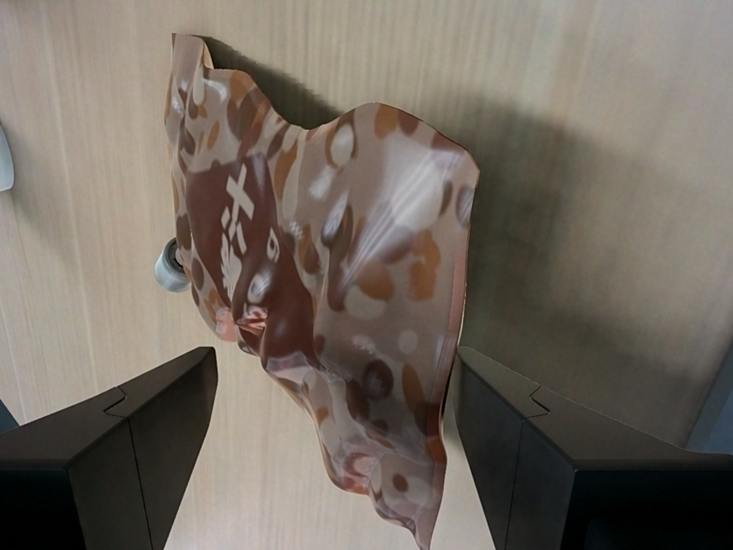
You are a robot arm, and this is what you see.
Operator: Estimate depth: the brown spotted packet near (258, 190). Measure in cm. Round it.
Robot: 21 cm
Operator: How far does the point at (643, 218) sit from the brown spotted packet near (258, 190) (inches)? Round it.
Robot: 4 in
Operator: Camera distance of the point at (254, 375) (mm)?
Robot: 312 mm
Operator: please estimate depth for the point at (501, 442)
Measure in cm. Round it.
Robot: 14 cm
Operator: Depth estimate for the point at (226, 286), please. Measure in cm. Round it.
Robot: 24 cm
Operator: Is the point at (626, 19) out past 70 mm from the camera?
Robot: yes
